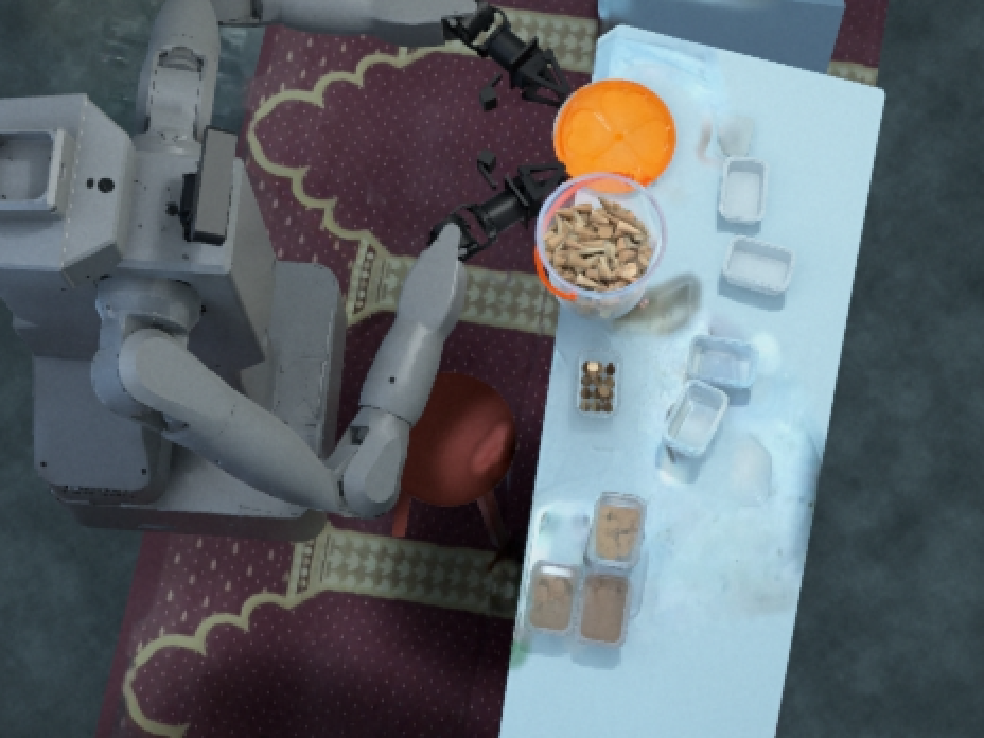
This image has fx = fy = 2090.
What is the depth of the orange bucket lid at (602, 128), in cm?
348.3
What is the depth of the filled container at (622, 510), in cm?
332.1
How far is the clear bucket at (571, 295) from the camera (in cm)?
327.8
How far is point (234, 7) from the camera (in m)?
3.557
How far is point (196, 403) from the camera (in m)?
3.129
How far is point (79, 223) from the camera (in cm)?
298.6
